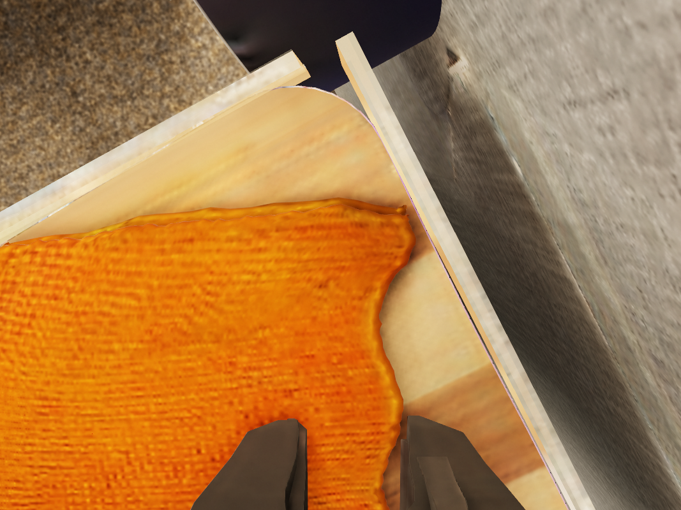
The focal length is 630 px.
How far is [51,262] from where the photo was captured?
0.137 meters

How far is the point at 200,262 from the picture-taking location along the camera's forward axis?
133 millimetres

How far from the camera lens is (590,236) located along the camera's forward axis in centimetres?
14.0

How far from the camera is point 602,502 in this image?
0.372 m

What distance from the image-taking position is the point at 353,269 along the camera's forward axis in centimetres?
13.5

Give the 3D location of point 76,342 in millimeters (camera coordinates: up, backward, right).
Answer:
(-18, -134, -56)

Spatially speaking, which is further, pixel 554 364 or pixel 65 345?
pixel 554 364

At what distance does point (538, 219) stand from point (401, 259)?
5.6cm

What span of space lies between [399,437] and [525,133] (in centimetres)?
7.8

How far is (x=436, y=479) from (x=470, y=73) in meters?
0.102

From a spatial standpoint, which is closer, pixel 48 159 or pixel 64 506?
pixel 64 506

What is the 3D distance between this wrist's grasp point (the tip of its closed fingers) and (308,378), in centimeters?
2.3

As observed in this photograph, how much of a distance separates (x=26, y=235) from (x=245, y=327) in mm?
56

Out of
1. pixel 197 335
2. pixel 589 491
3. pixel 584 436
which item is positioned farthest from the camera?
pixel 589 491

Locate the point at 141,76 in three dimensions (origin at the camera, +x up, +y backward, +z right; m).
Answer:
(0.185, -0.655, -0.206)

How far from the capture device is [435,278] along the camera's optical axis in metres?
0.144

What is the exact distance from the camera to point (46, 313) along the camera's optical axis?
137mm

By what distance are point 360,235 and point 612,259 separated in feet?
0.178

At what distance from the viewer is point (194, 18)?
2.109 ft

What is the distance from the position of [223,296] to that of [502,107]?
0.079 meters

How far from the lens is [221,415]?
138 millimetres

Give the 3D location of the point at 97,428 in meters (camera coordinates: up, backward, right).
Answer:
(-0.038, -0.138, -0.053)

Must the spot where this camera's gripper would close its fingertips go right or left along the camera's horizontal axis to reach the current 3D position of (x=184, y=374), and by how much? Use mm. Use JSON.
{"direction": "left", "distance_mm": 37}

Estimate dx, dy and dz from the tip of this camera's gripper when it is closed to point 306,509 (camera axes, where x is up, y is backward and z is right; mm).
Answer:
(1, 18, -9)

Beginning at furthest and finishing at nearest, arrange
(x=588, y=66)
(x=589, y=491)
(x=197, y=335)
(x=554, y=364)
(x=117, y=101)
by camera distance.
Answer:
(x=117, y=101) > (x=589, y=491) > (x=554, y=364) > (x=197, y=335) > (x=588, y=66)

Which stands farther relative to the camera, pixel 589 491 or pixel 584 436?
pixel 589 491

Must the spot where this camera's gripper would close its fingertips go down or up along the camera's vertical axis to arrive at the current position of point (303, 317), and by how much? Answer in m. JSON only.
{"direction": "up", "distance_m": 0.033}
